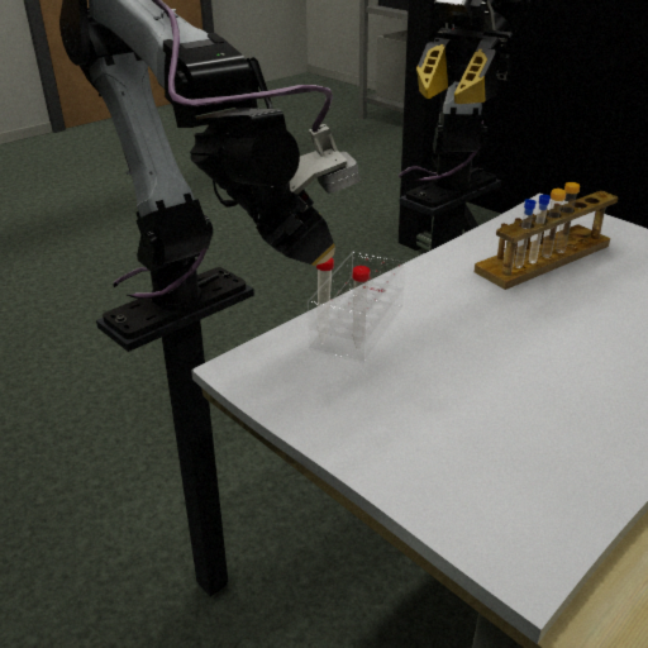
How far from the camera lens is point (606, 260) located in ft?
3.771

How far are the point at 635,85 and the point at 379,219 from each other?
1028 millimetres

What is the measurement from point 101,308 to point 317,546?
1.106 m

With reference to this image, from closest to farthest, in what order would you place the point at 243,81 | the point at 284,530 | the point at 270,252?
the point at 243,81
the point at 284,530
the point at 270,252

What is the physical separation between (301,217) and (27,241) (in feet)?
6.643

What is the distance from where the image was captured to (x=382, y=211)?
275.2 centimetres

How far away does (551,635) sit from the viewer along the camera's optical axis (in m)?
0.619

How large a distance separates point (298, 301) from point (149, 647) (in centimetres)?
116.2

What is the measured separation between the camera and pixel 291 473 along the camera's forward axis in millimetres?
1592

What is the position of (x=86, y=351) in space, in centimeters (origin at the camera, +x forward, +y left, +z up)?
(198.9, 65.0, -7.4)

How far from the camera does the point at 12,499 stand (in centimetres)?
153.3

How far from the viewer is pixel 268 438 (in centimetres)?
81.7

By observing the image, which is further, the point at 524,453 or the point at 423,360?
the point at 423,360

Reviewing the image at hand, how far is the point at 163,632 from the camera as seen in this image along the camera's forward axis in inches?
49.98

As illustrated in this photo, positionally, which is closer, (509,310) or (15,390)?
(509,310)

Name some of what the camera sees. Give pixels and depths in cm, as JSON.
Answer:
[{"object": "clear plastic tube rack", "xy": [336, 322], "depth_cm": 89.8}]

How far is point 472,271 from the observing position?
1.120 m

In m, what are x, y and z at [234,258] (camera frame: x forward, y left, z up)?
(2.439, 0.299, 0.219)
